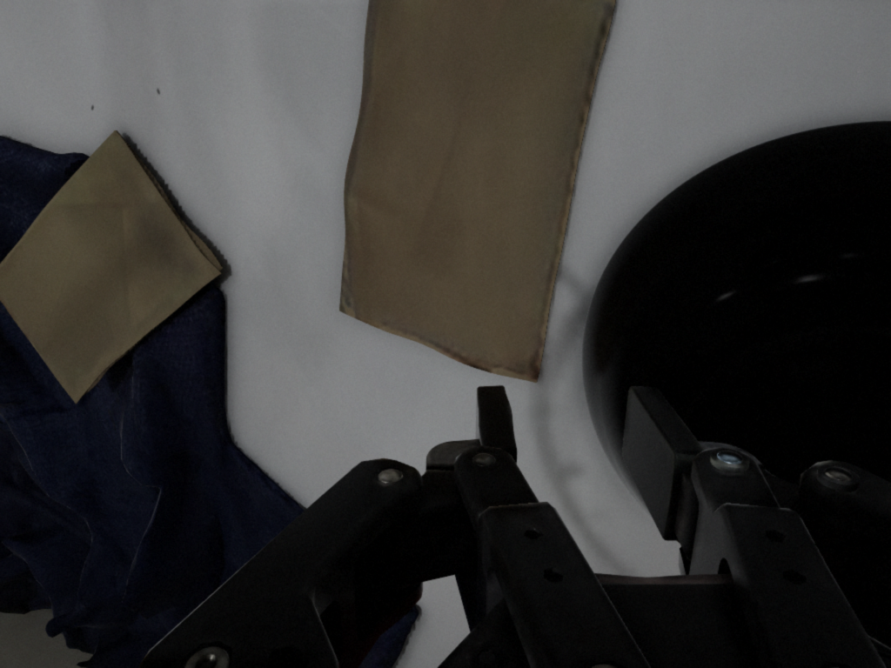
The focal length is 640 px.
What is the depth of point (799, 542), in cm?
9.3
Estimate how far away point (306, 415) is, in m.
0.392
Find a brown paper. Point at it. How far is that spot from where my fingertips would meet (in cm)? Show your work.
Where the fingertips would meet: at (563, 419), depth ~ 17.1 cm
Brown paper: at (121, 282), depth ~ 39.3 cm
Forward = object depth - fingertip depth = 39.3 - 17.1 = 22.2 cm
Right of the fingertips ~ -23.2 cm
Down from the fingertips ~ -5.5 cm
Distance = sqrt(forward**2 + right**2 + down**2) = sqrt(22.2**2 + (-23.2)**2 + (-5.5)**2) = 32.6 cm
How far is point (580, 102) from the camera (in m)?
0.247
